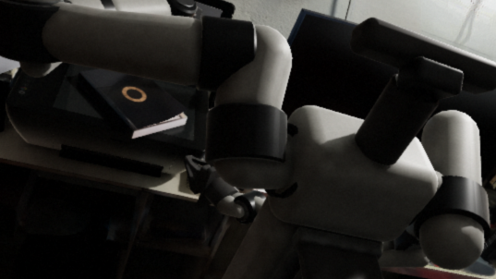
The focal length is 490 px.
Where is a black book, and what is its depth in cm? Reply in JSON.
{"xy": [118, 90], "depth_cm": 112.7}
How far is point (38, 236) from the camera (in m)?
1.717
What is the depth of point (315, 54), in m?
1.178
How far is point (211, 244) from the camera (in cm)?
150.4
